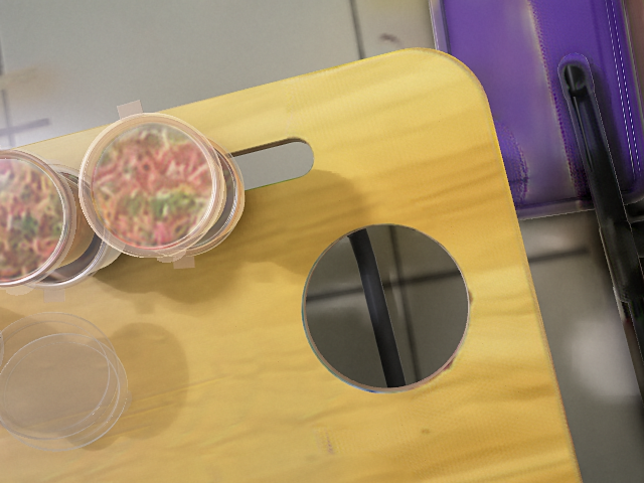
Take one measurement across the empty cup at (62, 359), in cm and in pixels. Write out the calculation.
True size ≈ 5.3 cm
Edges: (62, 313), (62, 437)
Size in pixels = 437 - 313 = 124 px
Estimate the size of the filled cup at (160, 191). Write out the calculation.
True size ≈ 5.5 cm
Edges: (90, 145), (212, 226)
Size in pixels = √((212 - 90)² + (226 - 145)²) = 146 px
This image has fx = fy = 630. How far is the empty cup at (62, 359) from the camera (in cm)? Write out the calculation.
Distance from the camera = focal length · true size / size in pixels = 630 · 5.3 / 124 = 26.9 cm
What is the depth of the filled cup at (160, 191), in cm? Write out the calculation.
Distance from the camera = focal length · true size / size in pixels = 630 · 5.5 / 146 = 23.7 cm
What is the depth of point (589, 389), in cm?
51.4
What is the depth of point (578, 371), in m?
0.515
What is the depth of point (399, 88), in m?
0.299
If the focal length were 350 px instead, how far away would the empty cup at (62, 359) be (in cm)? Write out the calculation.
Distance from the camera = focal length · true size / size in pixels = 350 · 5.3 / 124 = 15.0 cm
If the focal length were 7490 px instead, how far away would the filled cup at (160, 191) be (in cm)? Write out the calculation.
Distance from the camera = focal length · true size / size in pixels = 7490 · 5.5 / 146 = 282.2 cm
